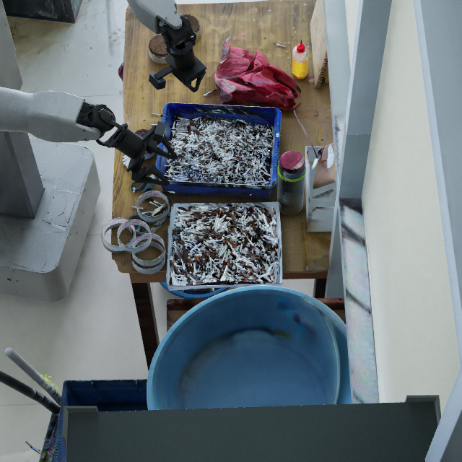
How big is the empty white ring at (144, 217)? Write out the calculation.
True size ≈ 9.0 cm
Edge pixels: (136, 206), (169, 206)
Size in pixels = 169 − 136 = 33 px
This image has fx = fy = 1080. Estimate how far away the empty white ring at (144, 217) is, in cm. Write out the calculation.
Depth = focal length × true size ÷ size in pixels = 1080 × 9.0 ÷ 33 = 294.5 cm
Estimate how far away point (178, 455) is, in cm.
131.9
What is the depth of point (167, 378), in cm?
249.9
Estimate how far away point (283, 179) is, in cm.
266.5
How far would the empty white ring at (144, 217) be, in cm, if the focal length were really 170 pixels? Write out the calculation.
Depth = focal length × true size ÷ size in pixels = 170 × 9.0 ÷ 33 = 46.4 cm
